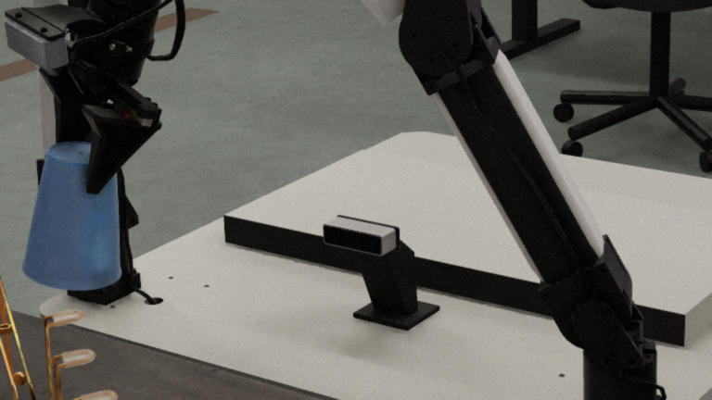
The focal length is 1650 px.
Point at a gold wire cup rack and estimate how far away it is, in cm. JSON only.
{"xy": [19, 380], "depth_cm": 112.8}
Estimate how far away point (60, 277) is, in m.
1.362
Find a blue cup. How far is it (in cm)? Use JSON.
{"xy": [82, 225], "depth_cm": 135.2}
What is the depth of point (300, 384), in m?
1.502
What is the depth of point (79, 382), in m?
1.519
